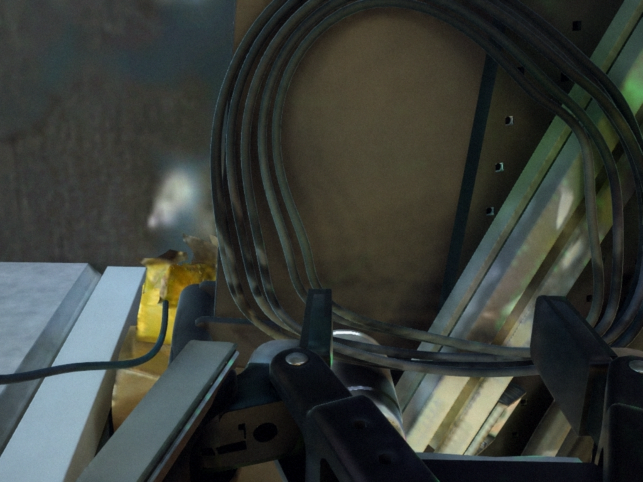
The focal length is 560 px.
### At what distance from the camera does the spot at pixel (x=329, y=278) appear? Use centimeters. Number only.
33.3

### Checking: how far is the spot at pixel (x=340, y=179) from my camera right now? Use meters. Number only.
0.314

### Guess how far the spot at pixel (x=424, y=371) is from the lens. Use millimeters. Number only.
288

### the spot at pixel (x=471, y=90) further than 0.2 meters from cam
yes

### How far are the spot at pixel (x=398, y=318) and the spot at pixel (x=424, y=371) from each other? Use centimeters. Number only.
6.4

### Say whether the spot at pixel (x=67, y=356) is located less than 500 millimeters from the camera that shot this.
no

